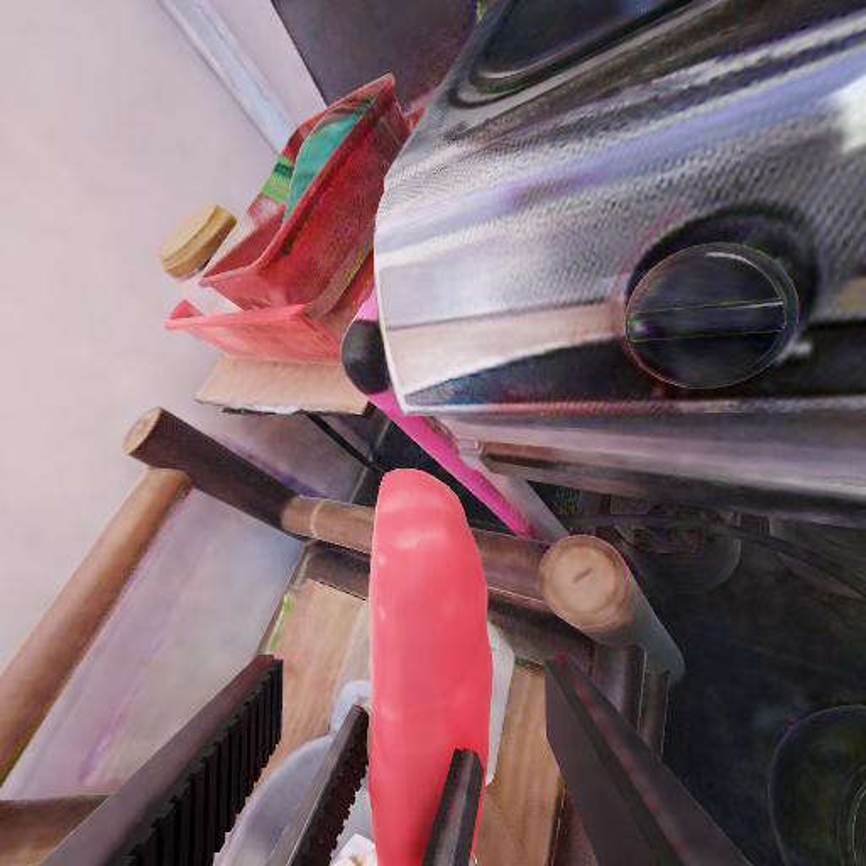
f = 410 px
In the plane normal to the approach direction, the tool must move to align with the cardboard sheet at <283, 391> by 0.143 m to the left and 0.131 m up.
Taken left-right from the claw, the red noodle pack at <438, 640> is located 0.007 m to the right.
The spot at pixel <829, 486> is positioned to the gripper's right.
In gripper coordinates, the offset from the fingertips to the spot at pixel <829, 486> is 0.181 m to the right, 0.051 m up and 0.059 m forward.
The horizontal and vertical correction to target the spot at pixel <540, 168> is 0.044 m to the right and 0.170 m up.
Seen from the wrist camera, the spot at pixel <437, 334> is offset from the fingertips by 0.007 m to the right.
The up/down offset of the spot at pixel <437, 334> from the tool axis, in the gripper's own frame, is 0.121 m up.
